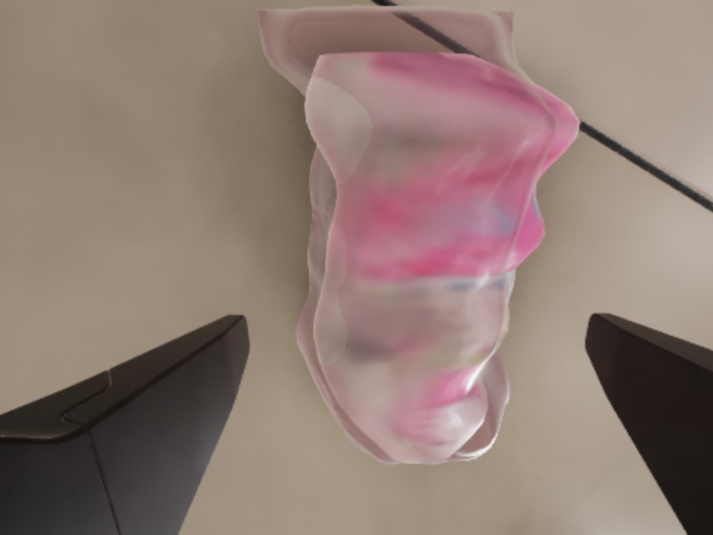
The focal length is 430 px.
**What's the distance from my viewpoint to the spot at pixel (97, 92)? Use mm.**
140

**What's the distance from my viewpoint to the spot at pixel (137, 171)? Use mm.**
148

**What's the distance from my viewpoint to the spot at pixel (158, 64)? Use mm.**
136

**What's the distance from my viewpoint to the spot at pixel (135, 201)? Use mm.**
151

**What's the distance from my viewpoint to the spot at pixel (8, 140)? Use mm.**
146

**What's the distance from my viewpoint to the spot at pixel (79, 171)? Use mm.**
149

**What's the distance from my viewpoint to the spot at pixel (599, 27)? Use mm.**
124

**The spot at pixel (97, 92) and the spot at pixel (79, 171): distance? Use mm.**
26

